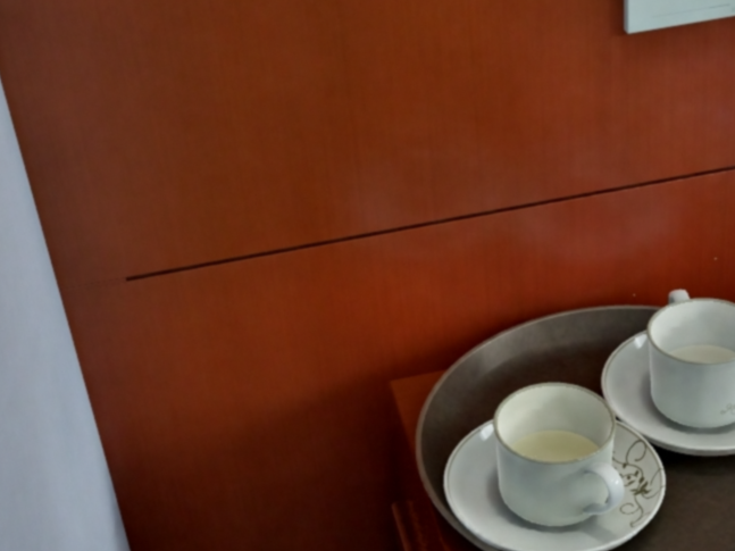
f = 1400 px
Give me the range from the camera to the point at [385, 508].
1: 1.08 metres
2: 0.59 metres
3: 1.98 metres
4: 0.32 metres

1

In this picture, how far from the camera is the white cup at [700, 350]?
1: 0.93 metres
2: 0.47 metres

1

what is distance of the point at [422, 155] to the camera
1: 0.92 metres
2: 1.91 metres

1

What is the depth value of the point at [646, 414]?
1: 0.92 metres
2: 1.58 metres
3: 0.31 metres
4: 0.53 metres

1

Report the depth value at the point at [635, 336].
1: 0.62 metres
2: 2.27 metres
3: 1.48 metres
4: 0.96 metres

4

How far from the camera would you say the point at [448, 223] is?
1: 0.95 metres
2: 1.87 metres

1

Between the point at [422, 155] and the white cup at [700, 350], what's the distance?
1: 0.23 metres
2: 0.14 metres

1

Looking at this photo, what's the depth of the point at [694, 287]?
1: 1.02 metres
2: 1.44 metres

1

